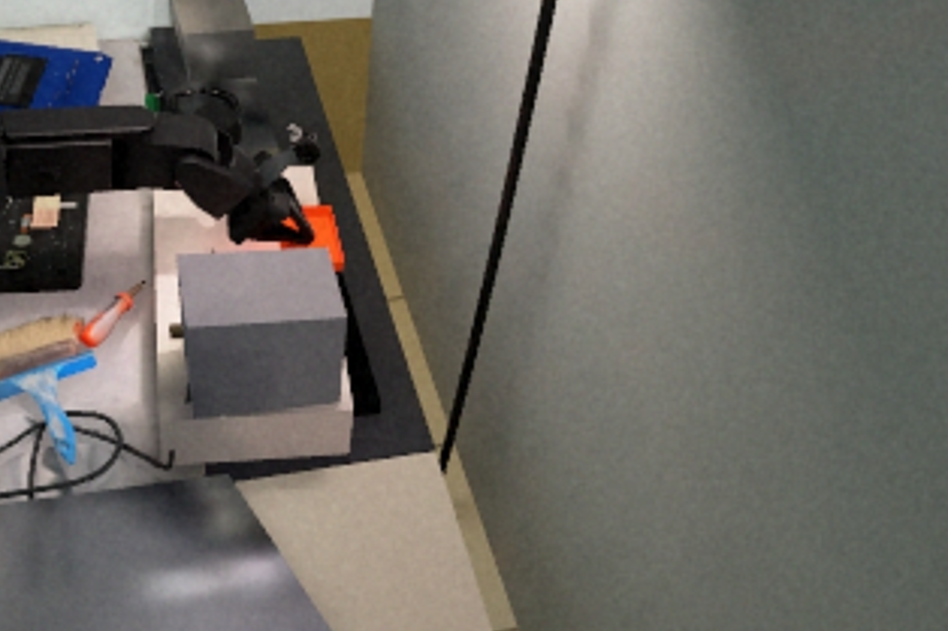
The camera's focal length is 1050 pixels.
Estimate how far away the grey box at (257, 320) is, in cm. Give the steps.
Real size ≈ 16.0 cm
Edges: (253, 251), (263, 410)
Size in pixels = √((263 − 253)² + (410 − 251)²) = 159 px
Depth = focal length × real size ÷ size in pixels = 1050 × 16.0 ÷ 159 = 105.7 cm
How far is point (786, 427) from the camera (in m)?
0.702
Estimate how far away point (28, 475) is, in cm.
107.2
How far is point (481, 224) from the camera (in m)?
1.277
